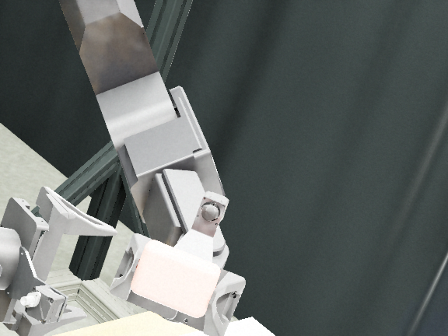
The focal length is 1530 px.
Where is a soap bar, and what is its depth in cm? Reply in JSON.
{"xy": [188, 285], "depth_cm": 148.6}
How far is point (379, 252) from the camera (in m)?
3.006
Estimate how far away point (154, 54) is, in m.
2.911
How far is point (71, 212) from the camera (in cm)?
139.1
